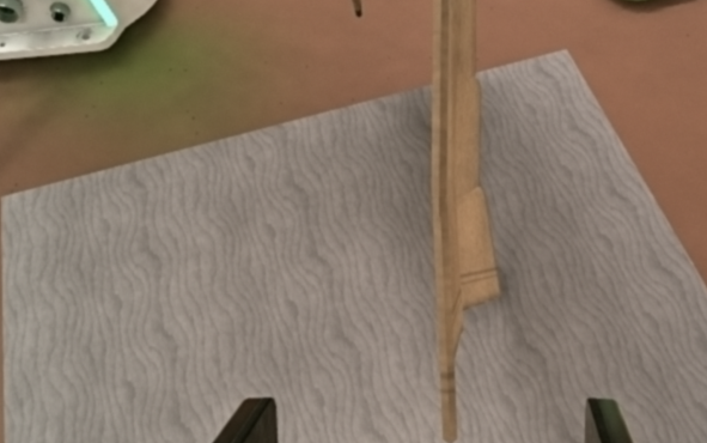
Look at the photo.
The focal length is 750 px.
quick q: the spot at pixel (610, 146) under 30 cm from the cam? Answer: No.
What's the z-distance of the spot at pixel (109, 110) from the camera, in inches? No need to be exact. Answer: Maybe 30 in.
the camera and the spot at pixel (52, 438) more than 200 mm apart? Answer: Yes.
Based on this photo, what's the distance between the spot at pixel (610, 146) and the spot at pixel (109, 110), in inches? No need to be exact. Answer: The distance is about 19 in.
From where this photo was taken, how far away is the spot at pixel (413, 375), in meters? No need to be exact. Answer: Somewhere near 0.46 m.
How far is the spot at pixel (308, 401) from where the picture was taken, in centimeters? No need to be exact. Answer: I'd say 46 cm.
